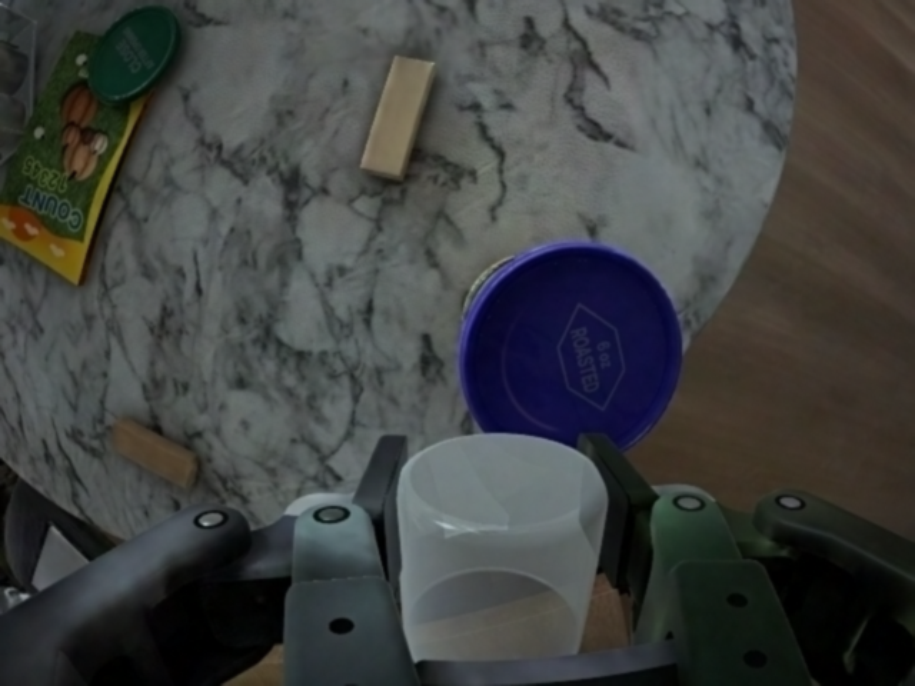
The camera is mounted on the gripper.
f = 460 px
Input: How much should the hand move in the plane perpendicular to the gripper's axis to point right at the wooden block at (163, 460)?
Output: Adjust 22.6 cm to the left and 8.1 cm down.
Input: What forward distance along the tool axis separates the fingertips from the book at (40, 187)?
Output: About 16.5 cm, forward only.
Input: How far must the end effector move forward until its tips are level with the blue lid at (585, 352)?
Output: Around 5.5 cm to go.
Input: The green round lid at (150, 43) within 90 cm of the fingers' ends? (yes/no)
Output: Yes.
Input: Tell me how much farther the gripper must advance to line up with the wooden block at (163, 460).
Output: It's 16.2 cm.
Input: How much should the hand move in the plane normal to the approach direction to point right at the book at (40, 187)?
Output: To center the book at (40, 187) on the tool axis, the gripper moves 35.2 cm to the left and 13.6 cm up.
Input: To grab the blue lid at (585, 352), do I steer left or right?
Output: The blue lid at (585, 352)? right.
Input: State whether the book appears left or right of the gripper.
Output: Left for the book.
